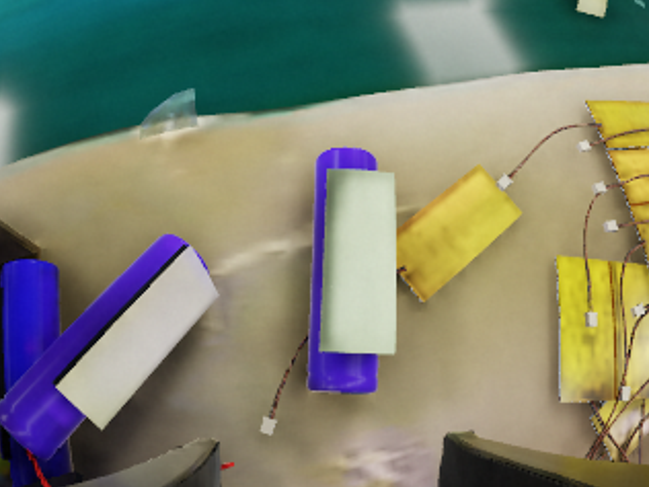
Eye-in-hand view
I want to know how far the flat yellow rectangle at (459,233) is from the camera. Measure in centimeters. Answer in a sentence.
The camera sees the flat yellow rectangle at (459,233) at a depth of 14.1 centimeters.

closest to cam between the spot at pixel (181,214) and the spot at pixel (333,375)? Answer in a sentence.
Between the spot at pixel (333,375) and the spot at pixel (181,214), the nearer to the camera turns out to be the spot at pixel (333,375).

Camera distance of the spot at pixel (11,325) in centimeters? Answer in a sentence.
The spot at pixel (11,325) lies at roughly 10.3 centimeters from the camera.

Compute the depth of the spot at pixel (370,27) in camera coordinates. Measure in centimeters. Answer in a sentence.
The distance between the lens and the spot at pixel (370,27) is 18.0 centimeters.

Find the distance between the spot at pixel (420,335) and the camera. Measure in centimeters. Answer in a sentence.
Looking through the camera, the spot at pixel (420,335) is about 13.3 centimeters away.

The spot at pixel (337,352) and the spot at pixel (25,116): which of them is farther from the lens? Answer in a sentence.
Seen from the camera, of the spot at pixel (337,352) and the spot at pixel (25,116) the further one is the spot at pixel (25,116).

